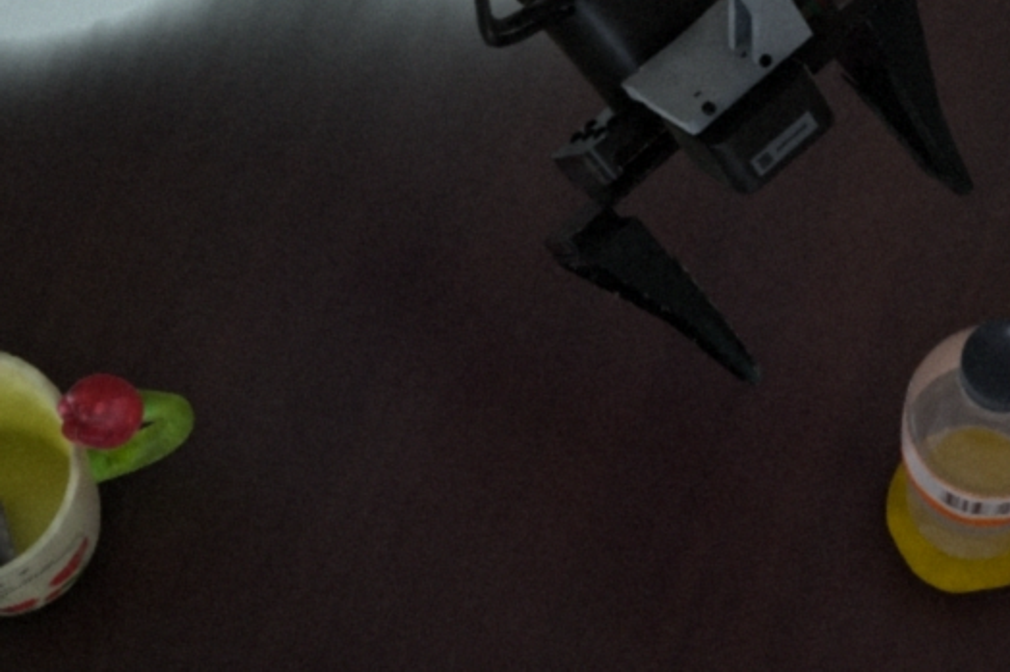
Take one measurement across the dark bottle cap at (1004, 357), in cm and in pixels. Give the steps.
Actual size ~ 3.0 cm
Opposite edges: (1004, 317), (1004, 409)
Size in pixels = 409 - 317 = 92 px
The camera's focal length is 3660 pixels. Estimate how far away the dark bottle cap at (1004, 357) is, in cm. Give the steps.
Depth = focal length * actual size / size in pixels = 3660 * 3.0 / 92 = 119.3 cm
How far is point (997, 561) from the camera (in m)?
1.383
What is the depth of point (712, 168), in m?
1.177
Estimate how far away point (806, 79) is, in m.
1.165
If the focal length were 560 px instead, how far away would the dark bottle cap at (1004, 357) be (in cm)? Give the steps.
Depth = focal length * actual size / size in pixels = 560 * 3.0 / 92 = 18.3 cm
